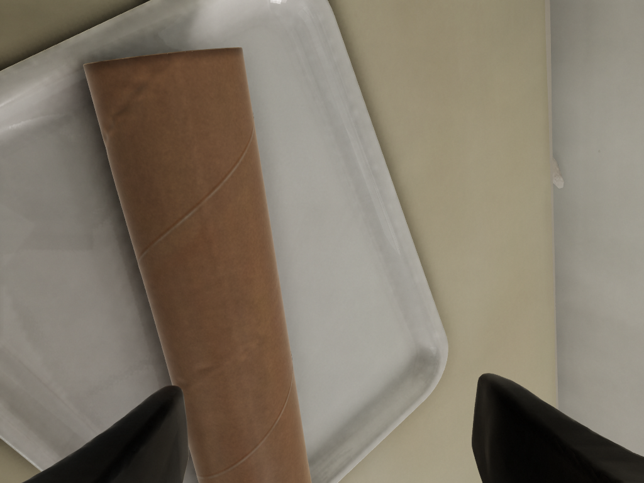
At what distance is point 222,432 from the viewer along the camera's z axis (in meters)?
0.18

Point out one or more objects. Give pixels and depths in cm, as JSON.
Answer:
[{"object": "brown empty cardboard tube", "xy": [219, 197], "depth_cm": 14.9}]

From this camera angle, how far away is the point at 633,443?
37.4 centimetres

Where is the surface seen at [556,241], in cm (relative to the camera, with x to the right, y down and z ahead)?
(17.4, 0.0, 35.1)

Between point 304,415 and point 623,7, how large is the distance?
0.911 ft

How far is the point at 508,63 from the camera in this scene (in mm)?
278

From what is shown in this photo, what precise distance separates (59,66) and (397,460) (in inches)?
11.97

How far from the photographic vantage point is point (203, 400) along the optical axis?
17.4cm

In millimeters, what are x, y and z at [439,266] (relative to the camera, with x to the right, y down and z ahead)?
(73, 16, 296)

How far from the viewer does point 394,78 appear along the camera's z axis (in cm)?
23.9

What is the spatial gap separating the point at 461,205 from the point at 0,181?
9.22 inches

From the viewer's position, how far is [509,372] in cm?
37.2

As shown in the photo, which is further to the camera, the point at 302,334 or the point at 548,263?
the point at 548,263

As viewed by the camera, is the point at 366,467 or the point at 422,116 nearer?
the point at 422,116

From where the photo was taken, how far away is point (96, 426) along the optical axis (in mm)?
204

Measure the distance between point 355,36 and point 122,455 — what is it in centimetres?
19.8

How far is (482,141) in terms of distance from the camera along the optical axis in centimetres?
28.4
